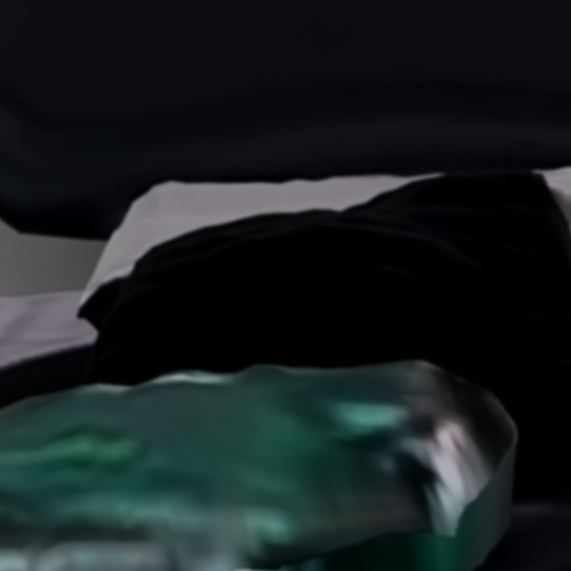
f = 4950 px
Operator: From where this photo was taken, how far away is the green packet @ (261, 439)? Measure in centimetres.
Robot: 128 cm
Operator: Taking depth into account, what's the distance between the spot at pixel (24, 86) and the green packet @ (261, 439)? Measure in centimetres.
Robot: 40 cm
Operator: Work out how far the spot at pixel (213, 12) is from the camera's viewpoint. Measure in centimetres.
Robot: 164 cm
Operator: I'd like the distance from the camera to the spot at pixel (11, 212). Measure in centimetres.
Robot: 166 cm
Operator: what depth is the spot at pixel (81, 522) at
Measure in centimetres.
Robot: 128 cm
Operator: Which is nearer to us in this shot, the spot at pixel (146, 137) or the spot at pixel (129, 320)?
Robot: The spot at pixel (129, 320)
Operator: In three-dimensional space, how far apart are the spot at pixel (129, 320) and the spot at pixel (543, 420)? Measure in centimetres.
Robot: 12 cm
